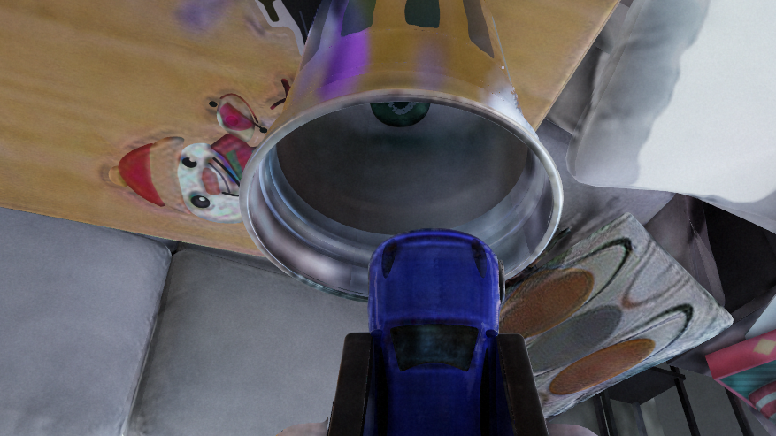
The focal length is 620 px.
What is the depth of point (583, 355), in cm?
118.0
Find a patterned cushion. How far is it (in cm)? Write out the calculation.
Pixel: (617, 279)
Endpoints: (573, 245), (640, 372)
Size in the image = sqrt((640 - 573)^2 + (372 - 245)^2) = 144 px
Real size ≈ 27.7 cm
Depth = focal length * real size / size in the image = 620 * 27.7 / 144 = 119.3 cm
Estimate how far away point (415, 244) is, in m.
0.151
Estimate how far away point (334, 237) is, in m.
0.224
